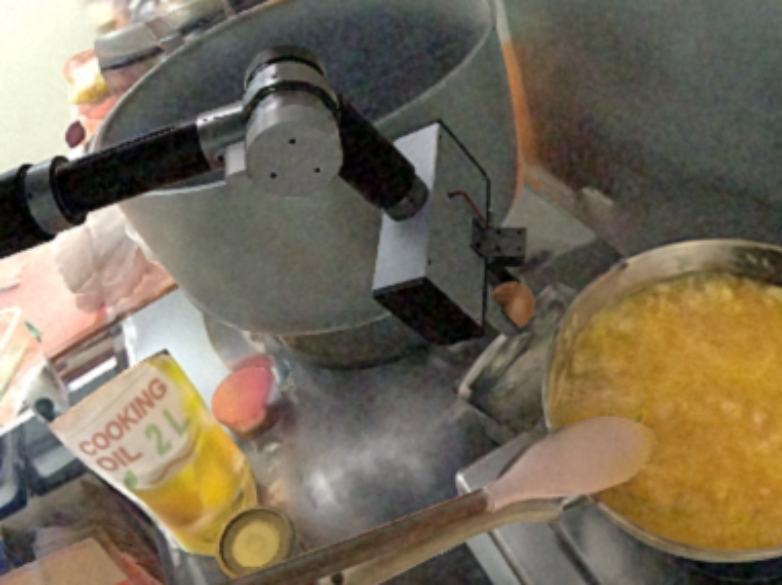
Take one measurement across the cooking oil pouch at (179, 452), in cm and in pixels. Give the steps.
Real span ≈ 12.5 cm
Endpoints: (125, 494), (219, 423)
Apparent span = √((219 - 125)² + (494 - 423)²) = 118 px
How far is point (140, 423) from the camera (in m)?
0.602
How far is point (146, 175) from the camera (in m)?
0.360
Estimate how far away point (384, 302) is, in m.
0.449
